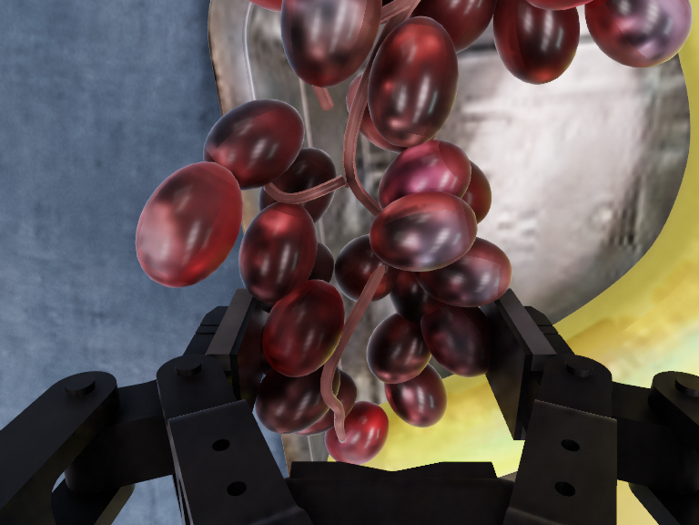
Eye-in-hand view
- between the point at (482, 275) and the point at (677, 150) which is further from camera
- the point at (677, 150)
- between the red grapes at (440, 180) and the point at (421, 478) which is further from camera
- the red grapes at (440, 180)
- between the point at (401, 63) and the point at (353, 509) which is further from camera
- the point at (401, 63)
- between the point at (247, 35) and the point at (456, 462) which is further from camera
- the point at (247, 35)
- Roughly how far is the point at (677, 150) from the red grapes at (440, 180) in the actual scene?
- 10.4cm
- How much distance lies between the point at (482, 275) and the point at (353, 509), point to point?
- 6.7cm
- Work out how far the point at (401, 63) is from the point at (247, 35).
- 6.6cm
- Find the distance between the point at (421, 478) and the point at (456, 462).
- 0.7cm
